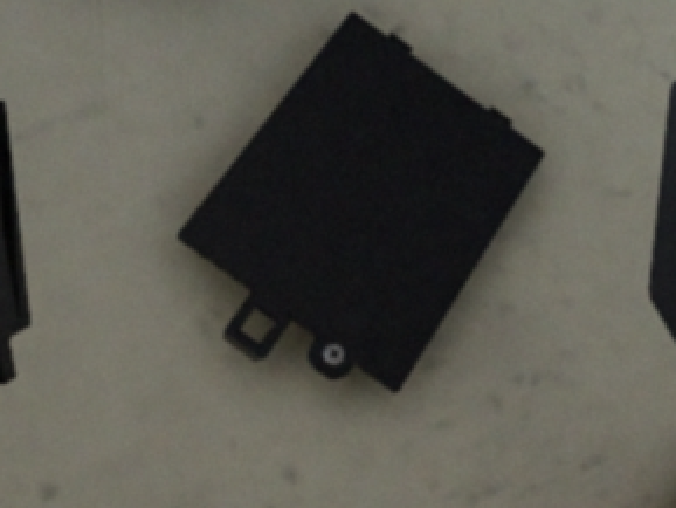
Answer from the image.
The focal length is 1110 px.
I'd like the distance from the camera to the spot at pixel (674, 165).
8.3 centimetres
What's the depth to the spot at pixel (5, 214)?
8.4 centimetres
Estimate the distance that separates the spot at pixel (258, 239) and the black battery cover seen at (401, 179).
2.8 centimetres
